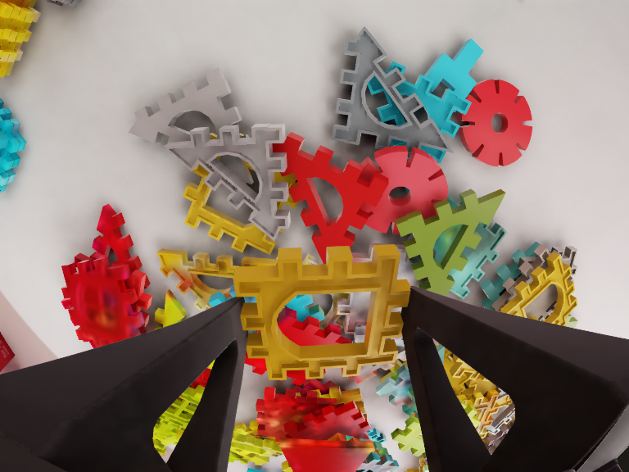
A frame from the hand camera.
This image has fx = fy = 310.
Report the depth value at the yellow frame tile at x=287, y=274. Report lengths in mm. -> 85mm
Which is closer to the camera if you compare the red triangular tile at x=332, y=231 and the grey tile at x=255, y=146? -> the grey tile
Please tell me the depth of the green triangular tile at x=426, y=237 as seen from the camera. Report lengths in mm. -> 134mm
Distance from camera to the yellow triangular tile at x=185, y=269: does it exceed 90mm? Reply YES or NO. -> YES
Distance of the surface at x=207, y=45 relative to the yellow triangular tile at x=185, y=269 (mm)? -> 113mm
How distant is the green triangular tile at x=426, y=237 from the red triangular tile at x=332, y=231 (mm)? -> 43mm
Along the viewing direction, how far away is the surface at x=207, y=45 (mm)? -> 121mm
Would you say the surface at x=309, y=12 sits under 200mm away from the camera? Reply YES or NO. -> YES
